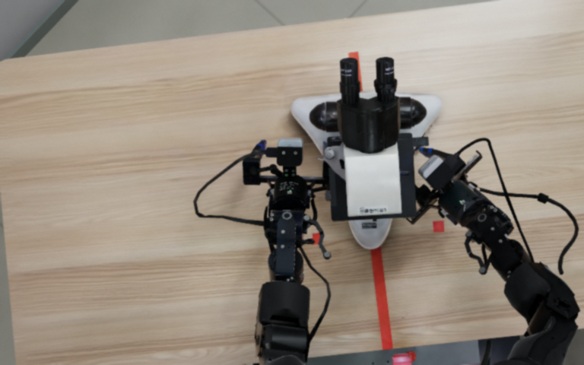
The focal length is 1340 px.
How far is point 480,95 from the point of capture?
2407 millimetres

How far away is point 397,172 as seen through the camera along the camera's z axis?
2.063m

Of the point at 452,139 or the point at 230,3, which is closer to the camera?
the point at 452,139

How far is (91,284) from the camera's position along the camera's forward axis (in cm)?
240.2

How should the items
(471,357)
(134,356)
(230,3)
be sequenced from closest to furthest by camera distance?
(134,356) < (471,357) < (230,3)

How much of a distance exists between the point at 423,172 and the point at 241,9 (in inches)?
44.37

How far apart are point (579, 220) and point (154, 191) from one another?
0.760 metres

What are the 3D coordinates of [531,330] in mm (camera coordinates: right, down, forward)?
(367, 226, 2047)

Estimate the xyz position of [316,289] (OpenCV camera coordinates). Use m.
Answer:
(0.044, 0.190, 2.382)

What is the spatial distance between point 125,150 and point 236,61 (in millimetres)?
258

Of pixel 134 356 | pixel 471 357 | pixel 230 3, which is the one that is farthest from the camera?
pixel 230 3

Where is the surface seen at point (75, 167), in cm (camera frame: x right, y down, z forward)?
(-39.3, -2.7, 242.7)

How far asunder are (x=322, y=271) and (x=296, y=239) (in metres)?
0.216

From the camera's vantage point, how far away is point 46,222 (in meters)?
2.418

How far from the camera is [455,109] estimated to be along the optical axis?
94.73 inches

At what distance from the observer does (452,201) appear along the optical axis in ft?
7.274

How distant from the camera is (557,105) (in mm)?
2398

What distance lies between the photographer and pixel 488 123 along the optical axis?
2400 millimetres

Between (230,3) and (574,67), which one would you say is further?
(230,3)

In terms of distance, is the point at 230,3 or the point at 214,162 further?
the point at 230,3

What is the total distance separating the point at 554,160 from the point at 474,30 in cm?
27.7

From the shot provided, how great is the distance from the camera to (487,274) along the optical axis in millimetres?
2371

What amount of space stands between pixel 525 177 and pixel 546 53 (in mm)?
229
